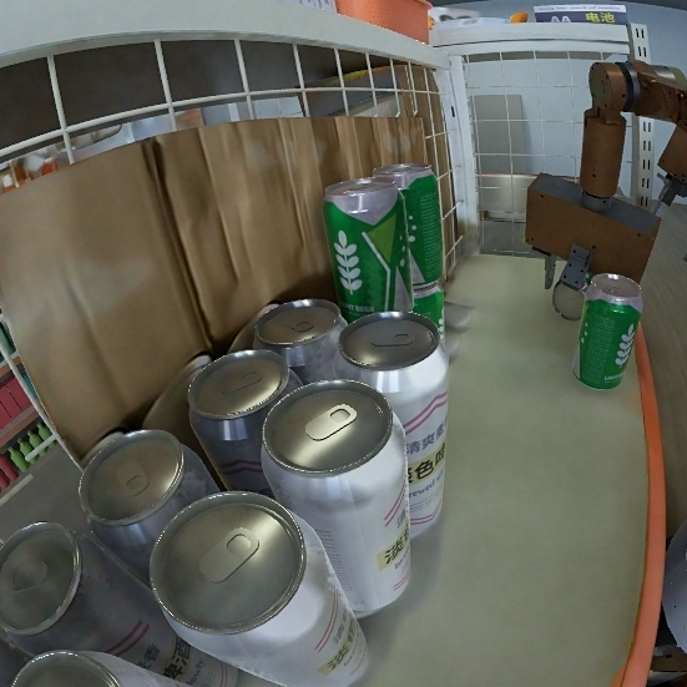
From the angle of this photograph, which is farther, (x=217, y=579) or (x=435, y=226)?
(x=435, y=226)

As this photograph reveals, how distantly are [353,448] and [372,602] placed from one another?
0.449 ft

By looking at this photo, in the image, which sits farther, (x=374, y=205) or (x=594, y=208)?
(x=594, y=208)

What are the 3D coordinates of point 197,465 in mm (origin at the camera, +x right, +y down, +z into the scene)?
(-63, 54, 151)

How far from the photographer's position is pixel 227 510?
122mm

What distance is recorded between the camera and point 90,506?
12.6 cm

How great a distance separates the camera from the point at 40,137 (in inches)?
4.16

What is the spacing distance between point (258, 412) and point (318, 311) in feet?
0.30

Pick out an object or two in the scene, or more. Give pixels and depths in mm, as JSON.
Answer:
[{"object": "tall silver can", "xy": [233, 569], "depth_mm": 101}, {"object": "green can", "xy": [372, 284], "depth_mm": 273}]

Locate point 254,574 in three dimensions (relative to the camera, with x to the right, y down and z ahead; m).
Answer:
(-0.026, 0.072, 0.100)

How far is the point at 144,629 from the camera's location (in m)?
0.11

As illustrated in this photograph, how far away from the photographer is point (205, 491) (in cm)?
14.4

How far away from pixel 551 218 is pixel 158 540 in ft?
1.48

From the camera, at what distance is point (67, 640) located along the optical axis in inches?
3.11

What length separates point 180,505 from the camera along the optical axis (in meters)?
0.13

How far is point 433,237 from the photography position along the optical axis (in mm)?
322

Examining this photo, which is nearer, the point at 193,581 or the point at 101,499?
the point at 193,581

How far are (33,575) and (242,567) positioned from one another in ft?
0.29
